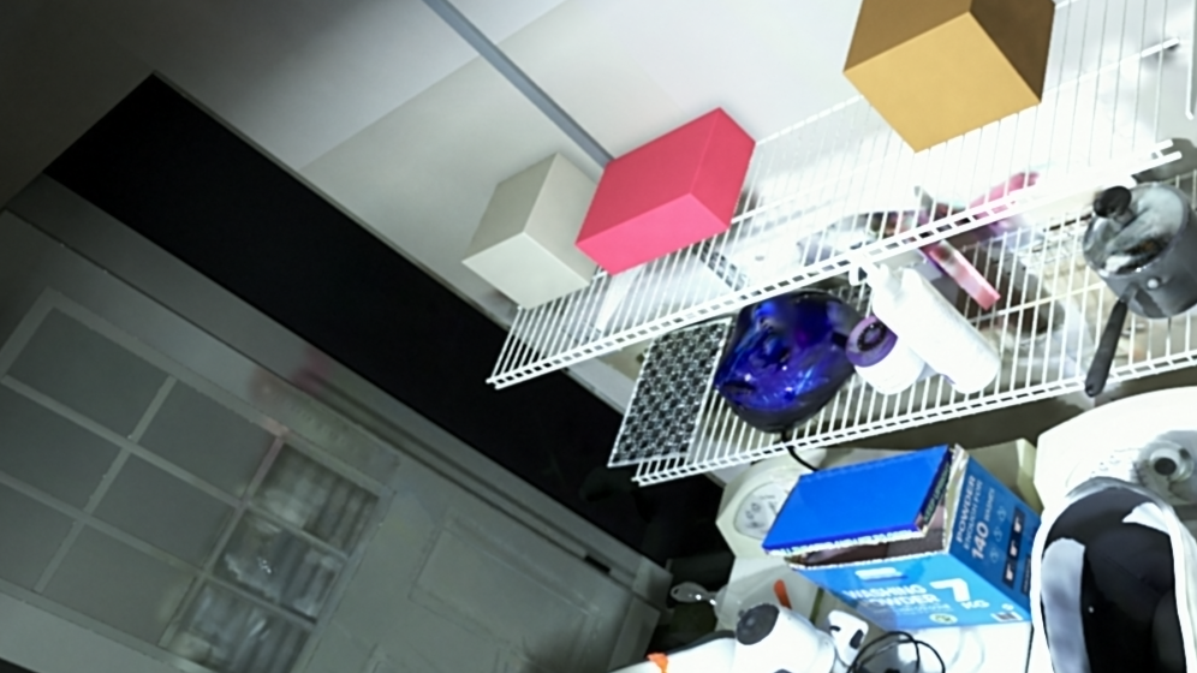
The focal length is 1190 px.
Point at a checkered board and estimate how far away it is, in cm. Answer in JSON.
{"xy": [654, 403], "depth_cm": 216.3}
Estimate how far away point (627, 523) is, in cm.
368.5
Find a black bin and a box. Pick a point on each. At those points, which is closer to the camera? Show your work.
Black bin: pixel (1123, 560), depth ≈ 154.7 cm
Box: pixel (708, 149), depth ≈ 171.7 cm
Depths: 154.7 < 171.7
Answer: black bin
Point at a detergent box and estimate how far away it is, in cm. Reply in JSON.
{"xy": [930, 535], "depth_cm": 197.2}
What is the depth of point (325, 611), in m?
2.893
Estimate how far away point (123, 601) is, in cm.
259.2
